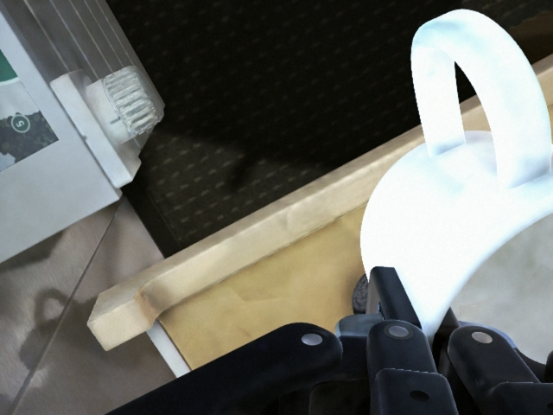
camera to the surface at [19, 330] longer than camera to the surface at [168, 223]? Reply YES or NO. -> NO
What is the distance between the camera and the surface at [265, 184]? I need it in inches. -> 40.3 inches or so.
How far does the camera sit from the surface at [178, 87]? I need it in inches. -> 38.0 inches or so.
